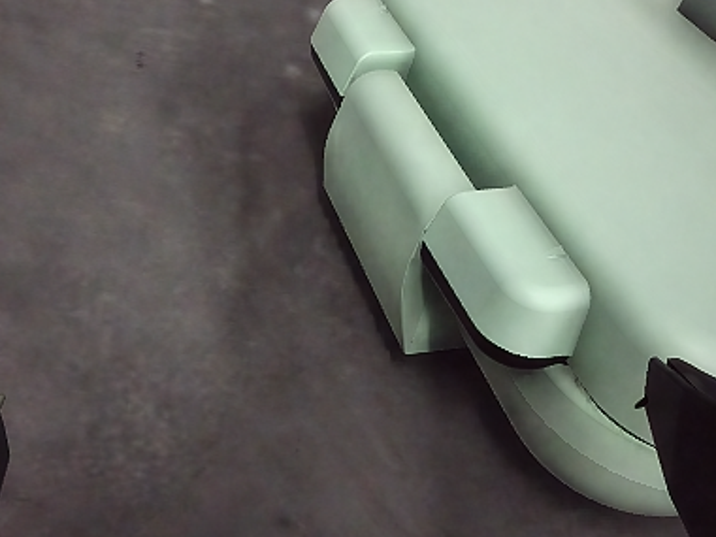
<question>Straight-line distance, the spot at pixel (x=360, y=59) to the spot at pixel (x=389, y=132)?
1) 19 millimeters 2) 37 millimeters 3) 74 millimeters</question>
<answer>2) 37 millimeters</answer>
<question>I'm wondering how far the spot at pixel (x=29, y=481) is from the spot at pixel (x=660, y=95).
1) 111 millimeters 2) 240 millimeters 3) 51 millimeters 4) 519 millimeters</question>
<answer>2) 240 millimeters</answer>
<question>From this vantage point, how far off is the spot at pixel (x=29, y=481)?
1) 512 millimeters 2) 246 millimeters 3) 118 millimeters</question>
<answer>2) 246 millimeters</answer>
<question>Now determine: the spot at pixel (x=360, y=59) or the spot at pixel (x=117, y=42), which is farther from the camera?
1) the spot at pixel (x=360, y=59) 2) the spot at pixel (x=117, y=42)</question>
<answer>2) the spot at pixel (x=117, y=42)</answer>
<question>Determine the additional camera distance of the spot at pixel (x=389, y=132) over the spot at pixel (x=605, y=317).
1) 106 millimeters 2) 63 millimeters</question>
<answer>2) 63 millimeters</answer>
<question>What's the range from the camera to the spot at pixel (x=660, y=95)?
1) 96 millimeters 2) 172 millimeters 3) 548 millimeters 4) 307 millimeters</question>
<answer>4) 307 millimeters</answer>
